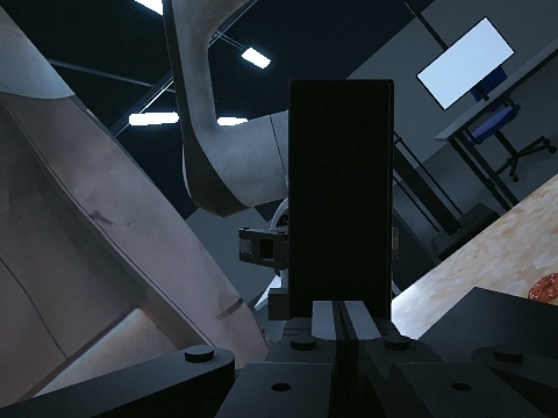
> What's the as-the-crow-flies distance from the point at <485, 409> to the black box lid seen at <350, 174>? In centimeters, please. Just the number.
8.6
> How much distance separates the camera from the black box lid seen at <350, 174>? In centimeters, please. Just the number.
13.1
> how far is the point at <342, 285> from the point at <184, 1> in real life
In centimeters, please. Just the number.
41.8
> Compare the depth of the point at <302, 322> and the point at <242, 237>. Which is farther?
point at <242, 237>
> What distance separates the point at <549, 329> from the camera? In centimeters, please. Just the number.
26.7
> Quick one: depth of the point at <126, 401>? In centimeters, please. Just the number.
6.8
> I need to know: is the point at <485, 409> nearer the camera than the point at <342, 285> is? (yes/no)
yes
